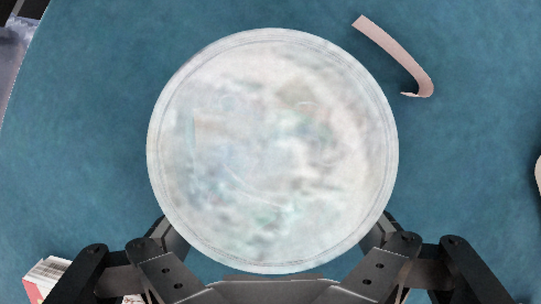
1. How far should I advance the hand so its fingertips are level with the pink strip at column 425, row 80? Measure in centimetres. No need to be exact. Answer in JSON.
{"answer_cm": 2}
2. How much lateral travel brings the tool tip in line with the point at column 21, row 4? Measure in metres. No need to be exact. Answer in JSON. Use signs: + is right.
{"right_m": -0.20}
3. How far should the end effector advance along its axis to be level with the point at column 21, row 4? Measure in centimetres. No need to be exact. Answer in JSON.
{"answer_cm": 4}
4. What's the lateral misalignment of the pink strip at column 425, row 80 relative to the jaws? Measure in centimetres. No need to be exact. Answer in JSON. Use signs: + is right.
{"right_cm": 9}
